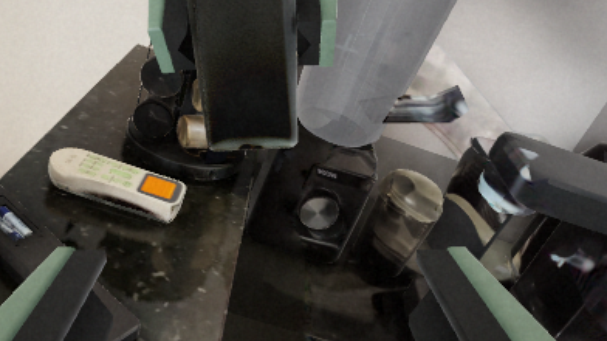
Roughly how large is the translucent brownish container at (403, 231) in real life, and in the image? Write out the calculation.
Real size ≈ 17.8 cm
Opposite edges: (374, 272), (422, 175)
Size in the image = √((422 − 374)² + (272 − 175)²) = 108 px
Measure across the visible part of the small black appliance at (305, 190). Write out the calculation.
Real size ≈ 17.9 cm
Opposite edges: (258, 174), (362, 209)
Size in the image = √((362 − 258)² + (209 − 174)²) = 110 px
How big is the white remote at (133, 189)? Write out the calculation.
Real size ≈ 14.2 cm
Opposite edges: (49, 161), (181, 205)
Size in the image = √((181 − 49)² + (205 − 161)²) = 139 px
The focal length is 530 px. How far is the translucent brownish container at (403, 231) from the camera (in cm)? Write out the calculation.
Distance from the camera = focal length × real size / size in the image = 530 × 17.8 / 108 = 87.4 cm
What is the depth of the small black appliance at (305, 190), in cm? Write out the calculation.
Distance from the camera = focal length × real size / size in the image = 530 × 17.9 / 110 = 86.2 cm
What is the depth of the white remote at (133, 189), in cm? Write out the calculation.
Distance from the camera = focal length × real size / size in the image = 530 × 14.2 / 139 = 54.1 cm
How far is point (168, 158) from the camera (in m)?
0.63
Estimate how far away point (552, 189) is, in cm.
60.5
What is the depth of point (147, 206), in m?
0.56
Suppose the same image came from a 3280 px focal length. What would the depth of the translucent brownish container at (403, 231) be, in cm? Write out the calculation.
Distance from the camera = focal length × real size / size in the image = 3280 × 17.8 / 108 = 540.6 cm
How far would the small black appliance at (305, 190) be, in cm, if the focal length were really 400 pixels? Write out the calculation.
Distance from the camera = focal length × real size / size in the image = 400 × 17.9 / 110 = 65.1 cm
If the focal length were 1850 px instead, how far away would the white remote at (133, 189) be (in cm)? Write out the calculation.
Distance from the camera = focal length × real size / size in the image = 1850 × 14.2 / 139 = 189.0 cm
